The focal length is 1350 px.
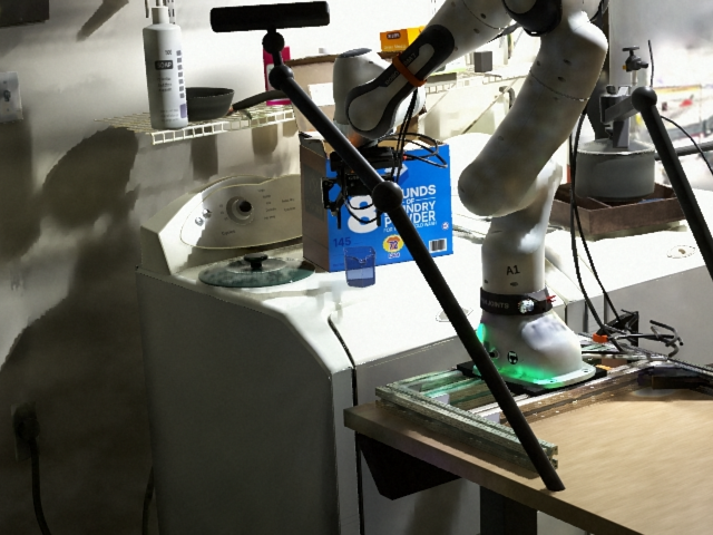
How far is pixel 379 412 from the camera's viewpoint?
2.34 m

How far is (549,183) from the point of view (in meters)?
2.36

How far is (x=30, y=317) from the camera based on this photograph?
3.06 meters

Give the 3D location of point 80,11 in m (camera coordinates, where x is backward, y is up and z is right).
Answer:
(-3.033, 0.574, -0.619)

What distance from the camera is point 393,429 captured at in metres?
2.25

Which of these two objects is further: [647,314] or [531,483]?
[647,314]

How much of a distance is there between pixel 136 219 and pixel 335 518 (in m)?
1.01

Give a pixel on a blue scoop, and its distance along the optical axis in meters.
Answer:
(360, 258), 2.739 meters

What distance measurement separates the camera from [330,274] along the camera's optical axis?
279.4 cm

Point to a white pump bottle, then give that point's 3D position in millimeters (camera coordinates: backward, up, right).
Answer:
(160, 77), at (-2825, 397, -408)

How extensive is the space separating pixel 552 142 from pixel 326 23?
1.596 ft

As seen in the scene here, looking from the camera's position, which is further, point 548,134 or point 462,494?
point 462,494

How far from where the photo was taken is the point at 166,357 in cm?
294.3

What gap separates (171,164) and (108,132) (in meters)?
0.19

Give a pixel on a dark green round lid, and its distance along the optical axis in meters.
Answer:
(291, 271), 2.788 meters

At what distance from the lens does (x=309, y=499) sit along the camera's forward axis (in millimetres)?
2603

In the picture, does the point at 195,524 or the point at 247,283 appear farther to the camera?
the point at 195,524

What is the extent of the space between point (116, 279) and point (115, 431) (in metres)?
0.37

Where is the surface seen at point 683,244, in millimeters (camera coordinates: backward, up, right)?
(-3102, 52, 748)

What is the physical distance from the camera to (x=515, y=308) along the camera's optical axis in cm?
234.2
